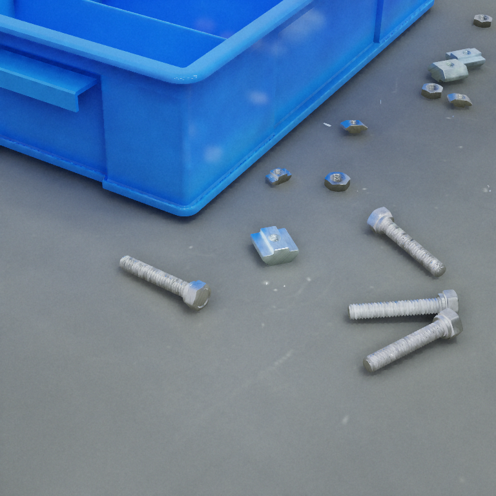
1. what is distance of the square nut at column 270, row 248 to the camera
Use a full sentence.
Relative to the camera, the square nut at column 270, row 248 sits at a depth of 486 mm.
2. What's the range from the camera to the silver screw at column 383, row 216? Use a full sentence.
Along the camera's viewing axis, the silver screw at column 383, row 216 is 506 mm out.
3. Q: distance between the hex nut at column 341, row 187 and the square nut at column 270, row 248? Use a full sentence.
The straight-line distance between the hex nut at column 341, row 187 and the square nut at column 270, row 248 is 76 mm.
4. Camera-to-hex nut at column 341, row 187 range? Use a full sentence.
Relative to the camera, the hex nut at column 341, row 187 sits at a depth of 542 mm.
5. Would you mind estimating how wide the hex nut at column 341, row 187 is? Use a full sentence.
Edge to edge, the hex nut at column 341, row 187 spans 14 mm.
